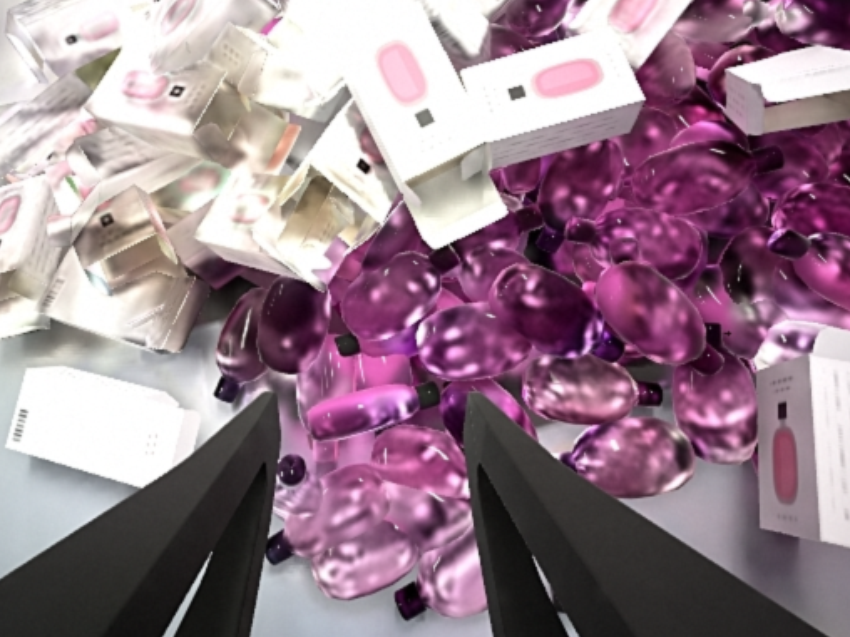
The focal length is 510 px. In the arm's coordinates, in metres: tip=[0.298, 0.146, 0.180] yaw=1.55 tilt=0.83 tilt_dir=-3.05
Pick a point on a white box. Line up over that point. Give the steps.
White box: at (829, 472)
Where the gripper would land: (411, 441)
Offset right in the picture ≈ 0.177 m
Offset up in the picture ≈ -0.013 m
Picture right, in the arm's axes = (cos(yaw), sin(yaw)) = (cos(1.55), sin(1.55)) = (0.021, 1.000)
Picture up, in the arm's axes = (-sin(yaw), cos(yaw)) = (-1.000, 0.021)
Move = offset right × picture right + offset up × picture up = 0.177 × (0.021, 1.000) + (-0.013) × (-1.000, 0.021) = (0.017, 0.177) m
Goal = tip + move = (0.298, 0.146) + (0.017, 0.177) = (0.315, 0.323) m
Length of the move = √(0.017² + 0.177²) = 0.178 m
Lined up before the move (within 0.02 m)? 0.178 ≥ 0.02, so no
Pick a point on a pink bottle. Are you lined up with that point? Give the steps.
Pink bottle: at (609, 387)
Where the gripper would land: (411, 441)
Offset right in the picture ≈ 0.109 m
Offset up in the picture ≈ 0.029 m
Picture right, in the arm's axes = (cos(yaw), sin(yaw)) = (cos(1.55), sin(1.55)) = (0.021, 1.000)
Picture up, in the arm's axes = (-sin(yaw), cos(yaw)) = (-1.000, 0.021)
Move = offset right × picture right + offset up × picture up = 0.109 × (0.021, 1.000) + 0.029 × (-1.000, 0.021) = (-0.027, 0.110) m
Goal = tip + move = (0.298, 0.146) + (-0.027, 0.110) = (0.271, 0.256) m
Length of the move = √((-0.027)² + 0.110²) = 0.113 m
Lined up (within 0.02 m)? 0.113 ≥ 0.02, so no
